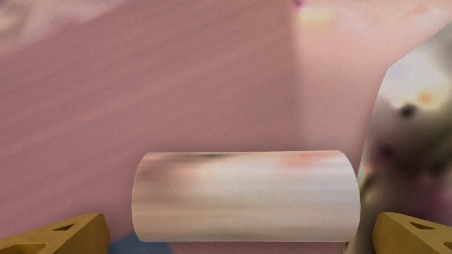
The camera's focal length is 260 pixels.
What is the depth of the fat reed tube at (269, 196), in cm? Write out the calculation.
Physical size ≈ 6.6 cm
Edges: (131, 196), (359, 196)
Size in pixels = 359 - 131 = 228 px
Depth = focal length · physical size / size in pixels = 260 · 6.6 / 228 = 7.5 cm
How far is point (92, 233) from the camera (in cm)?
8.5
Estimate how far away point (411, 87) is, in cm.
12.0
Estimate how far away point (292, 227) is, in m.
0.078
